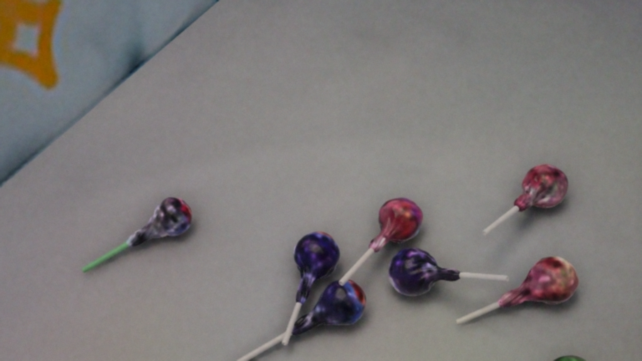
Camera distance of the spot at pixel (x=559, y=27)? ~27.9 in.
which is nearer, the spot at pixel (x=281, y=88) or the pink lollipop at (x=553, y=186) The pink lollipop at (x=553, y=186).
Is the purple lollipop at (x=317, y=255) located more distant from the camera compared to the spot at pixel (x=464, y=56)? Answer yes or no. No.
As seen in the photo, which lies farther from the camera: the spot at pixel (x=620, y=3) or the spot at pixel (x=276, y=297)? The spot at pixel (x=620, y=3).
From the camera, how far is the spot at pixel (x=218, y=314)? ~22.3 in.
